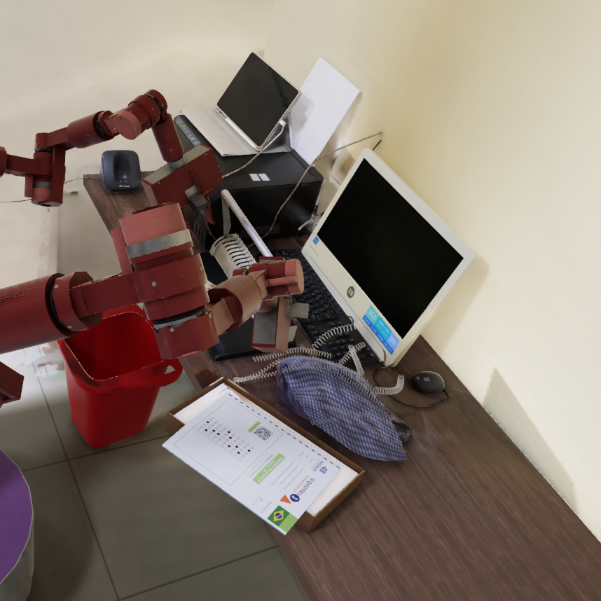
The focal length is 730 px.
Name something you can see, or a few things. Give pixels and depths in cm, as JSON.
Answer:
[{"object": "dark wedge-shaped electronic gadget", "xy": [122, 168], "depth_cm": 201.3}, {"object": "cardboard box", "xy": [174, 424], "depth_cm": 136.7}, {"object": "white printed paper", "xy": [232, 465], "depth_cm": 130.1}]

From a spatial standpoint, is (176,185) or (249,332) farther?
(249,332)

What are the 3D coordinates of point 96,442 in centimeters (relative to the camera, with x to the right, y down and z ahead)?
(-64.5, 44.8, 225.4)

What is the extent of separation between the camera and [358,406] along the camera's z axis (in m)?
1.453

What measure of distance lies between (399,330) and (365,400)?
0.260 meters

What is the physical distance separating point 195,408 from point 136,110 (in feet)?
1.903

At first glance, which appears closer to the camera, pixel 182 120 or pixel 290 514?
pixel 290 514

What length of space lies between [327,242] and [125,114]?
683 mm

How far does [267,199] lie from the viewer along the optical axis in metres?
1.893

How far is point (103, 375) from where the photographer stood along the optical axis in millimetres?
2372

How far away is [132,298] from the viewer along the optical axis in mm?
762

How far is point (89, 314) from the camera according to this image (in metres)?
0.782

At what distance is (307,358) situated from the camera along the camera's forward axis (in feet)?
4.888

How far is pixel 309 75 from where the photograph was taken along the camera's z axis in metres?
2.067

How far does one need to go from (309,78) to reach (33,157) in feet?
2.681

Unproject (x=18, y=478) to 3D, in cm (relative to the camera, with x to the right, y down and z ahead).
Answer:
(-70.8, 44.7, 177.8)

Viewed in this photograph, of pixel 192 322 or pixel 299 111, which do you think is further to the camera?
pixel 299 111

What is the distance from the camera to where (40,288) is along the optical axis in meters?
0.782
